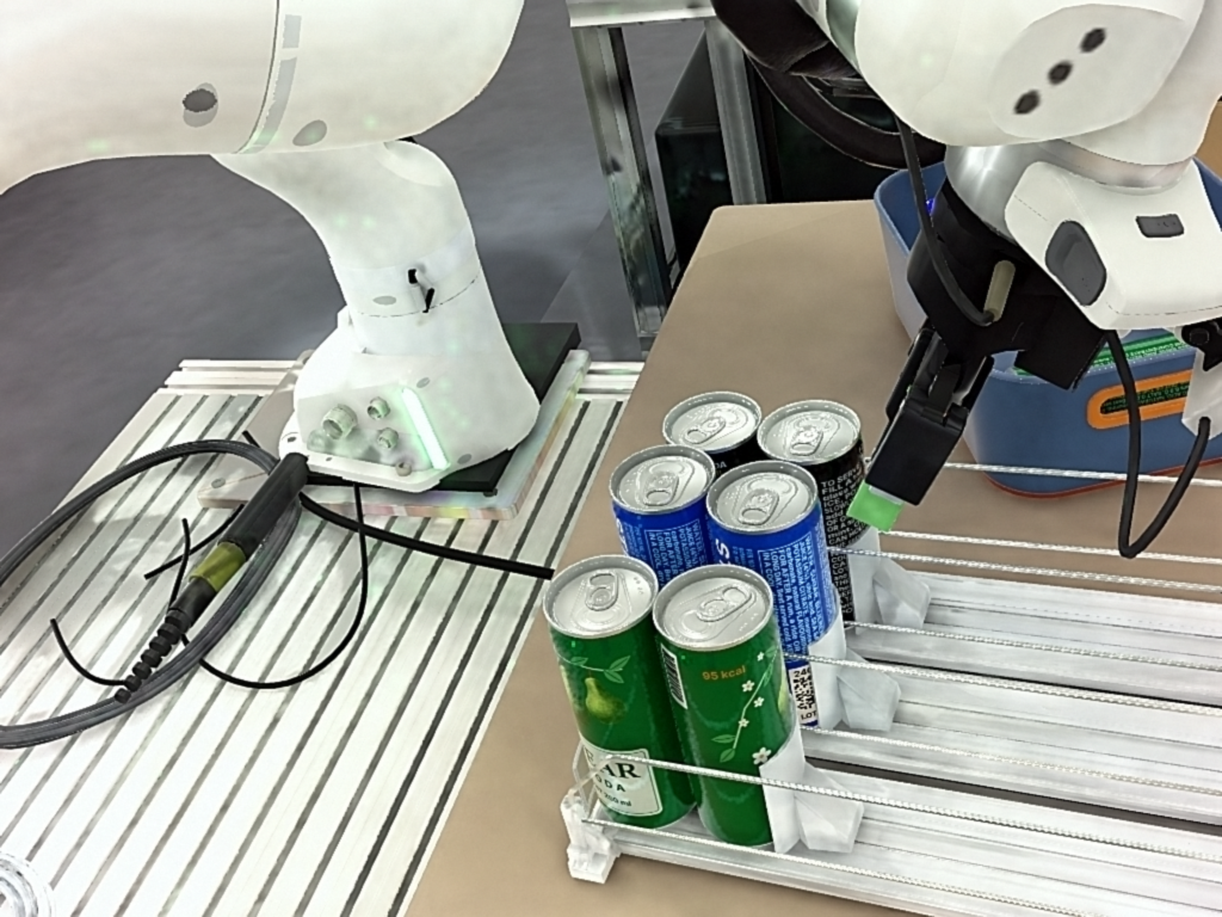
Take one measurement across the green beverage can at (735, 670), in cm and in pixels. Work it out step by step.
Actual size ≈ 5.1 cm
Endpoints: (668, 683), (783, 661)
Apparent size = √((783 − 668)² + (683 − 661)²) = 117 px
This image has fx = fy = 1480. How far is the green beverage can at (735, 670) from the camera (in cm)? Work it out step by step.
Depth = focal length × actual size / apparent size = 1480 × 5.1 / 117 = 64.5 cm
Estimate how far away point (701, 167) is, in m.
2.371
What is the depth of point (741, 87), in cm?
219.1
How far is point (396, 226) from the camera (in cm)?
108.4
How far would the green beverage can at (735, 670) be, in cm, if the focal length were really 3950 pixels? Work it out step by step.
Depth = focal length × actual size / apparent size = 3950 × 5.1 / 117 = 172.2 cm
